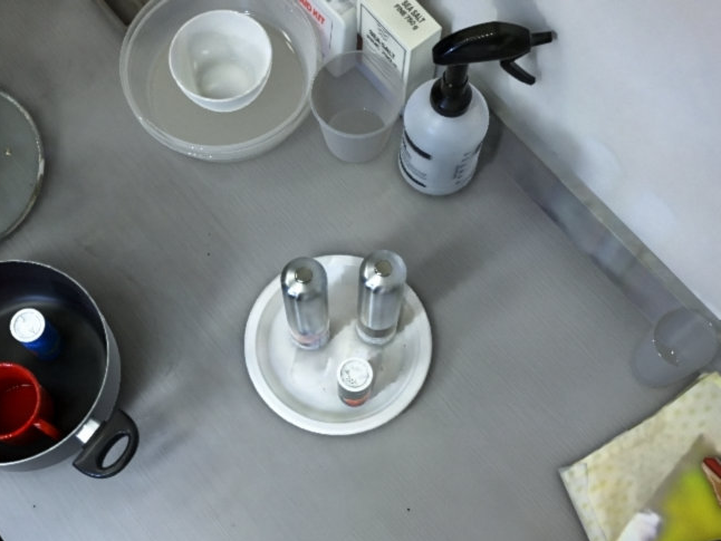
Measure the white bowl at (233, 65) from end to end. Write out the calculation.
Real span ≈ 13.0 cm
Edges: (168, 60), (272, 60)
Span in the image = 272 - 168 = 104 px
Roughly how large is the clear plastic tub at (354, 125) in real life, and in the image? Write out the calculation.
Real span ≈ 13.5 cm
Edges: (329, 149), (378, 54)
Span in the image = √((378 - 329)² + (149 - 54)²) = 107 px
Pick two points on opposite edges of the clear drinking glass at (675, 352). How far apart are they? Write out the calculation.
Real span ≈ 7.0 cm
Edges: (657, 319), (687, 374)
Span in the image = √((687 - 657)² + (374 - 319)²) = 63 px
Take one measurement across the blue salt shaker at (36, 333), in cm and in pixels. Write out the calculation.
Real span ≈ 3.8 cm
Edges: (25, 345), (49, 322)
Span in the image = √((49 - 25)² + (345 - 322)²) = 33 px
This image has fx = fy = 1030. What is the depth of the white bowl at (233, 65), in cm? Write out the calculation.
Depth = focal length · real span / span in the image = 1030 · 13.0 / 104 = 128.8 cm
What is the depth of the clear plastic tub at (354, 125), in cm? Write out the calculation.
Depth = focal length · real span / span in the image = 1030 · 13.5 / 107 = 130.0 cm
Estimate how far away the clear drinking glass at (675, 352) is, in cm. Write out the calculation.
Depth = focal length · real span / span in the image = 1030 · 7.0 / 63 = 114.4 cm
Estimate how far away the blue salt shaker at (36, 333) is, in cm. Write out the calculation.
Depth = focal length · real span / span in the image = 1030 · 3.8 / 33 = 118.6 cm
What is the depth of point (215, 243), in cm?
132.5
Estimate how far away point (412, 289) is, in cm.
129.5
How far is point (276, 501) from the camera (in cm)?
122.7
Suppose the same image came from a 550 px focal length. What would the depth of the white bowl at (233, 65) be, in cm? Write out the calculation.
Depth = focal length · real span / span in the image = 550 · 13.0 / 104 = 68.8 cm
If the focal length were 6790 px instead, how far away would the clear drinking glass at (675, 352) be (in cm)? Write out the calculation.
Depth = focal length · real span / span in the image = 6790 · 7.0 / 63 = 754.4 cm
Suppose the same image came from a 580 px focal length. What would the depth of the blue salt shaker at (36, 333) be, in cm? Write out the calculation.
Depth = focal length · real span / span in the image = 580 · 3.8 / 33 = 66.8 cm
